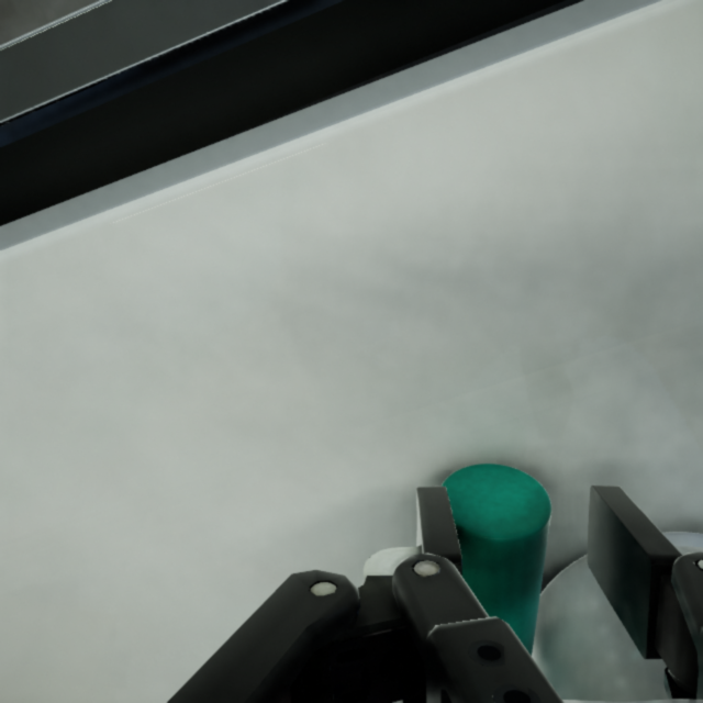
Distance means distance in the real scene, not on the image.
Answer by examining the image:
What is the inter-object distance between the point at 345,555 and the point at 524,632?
0.180ft

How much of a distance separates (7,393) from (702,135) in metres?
0.176

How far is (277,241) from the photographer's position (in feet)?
0.497

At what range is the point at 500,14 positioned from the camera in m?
0.175

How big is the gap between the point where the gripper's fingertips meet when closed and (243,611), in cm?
9.8

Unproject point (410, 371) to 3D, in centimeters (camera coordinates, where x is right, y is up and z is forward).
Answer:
(1.5, -0.5, 16.8)

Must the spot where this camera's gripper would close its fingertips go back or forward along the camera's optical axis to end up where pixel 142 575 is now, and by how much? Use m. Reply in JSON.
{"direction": "forward", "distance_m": 0.041}

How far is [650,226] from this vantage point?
14.8cm

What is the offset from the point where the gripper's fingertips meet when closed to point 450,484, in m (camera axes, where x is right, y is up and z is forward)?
(-0.014, 0.007, 0.009)

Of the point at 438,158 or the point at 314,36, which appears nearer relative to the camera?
the point at 438,158

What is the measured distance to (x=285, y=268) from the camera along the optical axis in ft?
0.508

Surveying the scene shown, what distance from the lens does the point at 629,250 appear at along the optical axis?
151 mm

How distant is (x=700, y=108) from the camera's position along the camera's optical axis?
0.136m

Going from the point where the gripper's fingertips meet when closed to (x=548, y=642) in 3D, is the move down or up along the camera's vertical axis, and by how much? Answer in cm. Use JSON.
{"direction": "down", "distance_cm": 4.1}

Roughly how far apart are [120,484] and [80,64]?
11.7 cm

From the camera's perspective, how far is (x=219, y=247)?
0.500 ft

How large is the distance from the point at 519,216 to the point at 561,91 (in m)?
0.027

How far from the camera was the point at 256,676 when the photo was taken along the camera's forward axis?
0.092 m

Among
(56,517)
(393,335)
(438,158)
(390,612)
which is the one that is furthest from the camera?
(56,517)

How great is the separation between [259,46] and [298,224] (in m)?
0.063

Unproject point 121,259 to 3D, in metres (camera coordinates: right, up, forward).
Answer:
(-0.053, 0.021, 0.154)

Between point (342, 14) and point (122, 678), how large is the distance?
0.224m

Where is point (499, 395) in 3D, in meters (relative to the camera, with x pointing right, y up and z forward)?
(0.038, -0.011, 0.171)

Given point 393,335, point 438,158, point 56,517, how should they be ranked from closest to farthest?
point 438,158 < point 393,335 < point 56,517

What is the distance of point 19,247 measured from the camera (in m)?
0.154

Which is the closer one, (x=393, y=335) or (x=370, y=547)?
(x=393, y=335)
